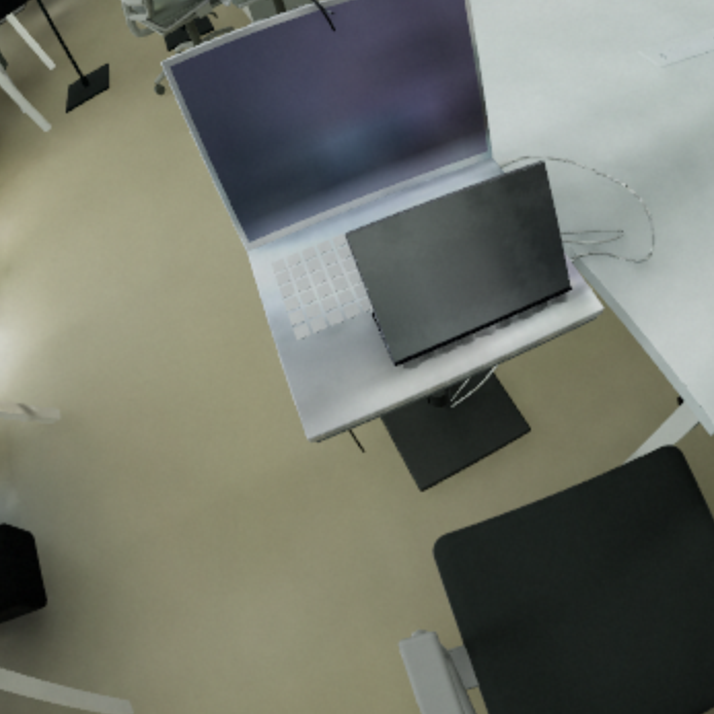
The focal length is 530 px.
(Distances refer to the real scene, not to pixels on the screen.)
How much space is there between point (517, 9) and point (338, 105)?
0.77 metres

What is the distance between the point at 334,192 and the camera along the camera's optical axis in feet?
1.90

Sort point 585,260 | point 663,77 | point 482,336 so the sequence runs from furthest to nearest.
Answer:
point 663,77
point 585,260
point 482,336

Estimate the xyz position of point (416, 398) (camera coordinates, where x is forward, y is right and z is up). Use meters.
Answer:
(0.497, 0.056, -0.039)

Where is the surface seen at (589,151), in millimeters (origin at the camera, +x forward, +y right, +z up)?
(716, 357, 316)

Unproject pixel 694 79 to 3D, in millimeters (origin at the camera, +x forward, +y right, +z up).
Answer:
(754, 633, 519)

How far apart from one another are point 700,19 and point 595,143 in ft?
1.98

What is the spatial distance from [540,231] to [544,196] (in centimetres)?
3.4

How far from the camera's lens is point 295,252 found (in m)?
0.59

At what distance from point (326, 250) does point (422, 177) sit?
0.478ft

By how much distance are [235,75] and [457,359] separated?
353mm

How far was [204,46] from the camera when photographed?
0.43 meters

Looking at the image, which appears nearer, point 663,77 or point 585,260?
point 585,260

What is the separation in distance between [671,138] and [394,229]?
23.40 inches

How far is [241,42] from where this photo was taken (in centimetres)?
43.4

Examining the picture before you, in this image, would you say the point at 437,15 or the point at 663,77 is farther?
the point at 663,77

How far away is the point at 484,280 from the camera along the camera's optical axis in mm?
473

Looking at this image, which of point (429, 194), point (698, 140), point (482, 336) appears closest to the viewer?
point (482, 336)

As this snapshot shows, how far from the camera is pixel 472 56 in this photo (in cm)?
50.0

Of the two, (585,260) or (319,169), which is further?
(585,260)

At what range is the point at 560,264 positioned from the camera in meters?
0.48

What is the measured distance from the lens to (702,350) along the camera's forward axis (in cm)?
54.0

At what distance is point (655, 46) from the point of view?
814 mm
